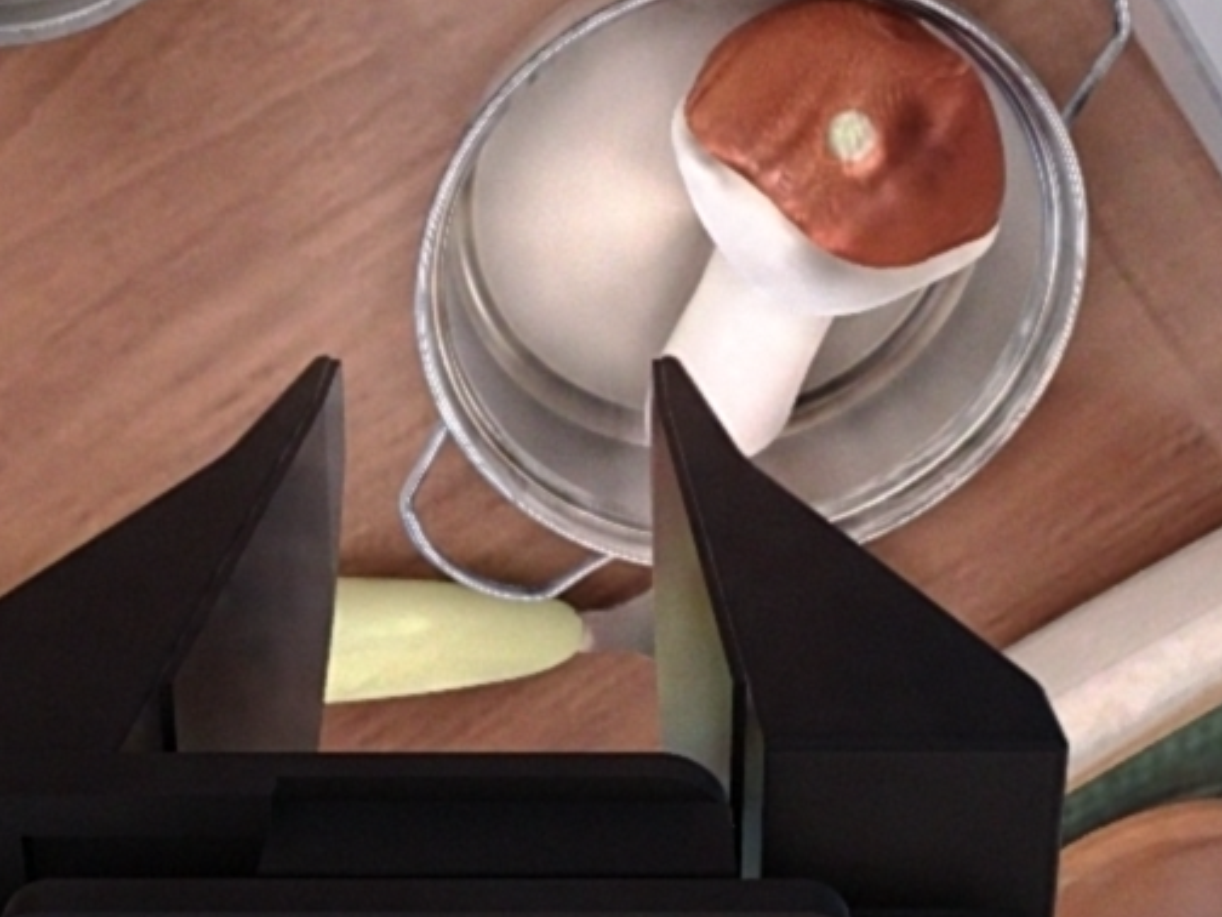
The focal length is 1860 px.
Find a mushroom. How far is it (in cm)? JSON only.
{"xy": [871, 197], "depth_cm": 24.7}
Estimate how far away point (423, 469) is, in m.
0.282
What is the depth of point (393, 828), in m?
0.116
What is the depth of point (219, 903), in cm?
10.7
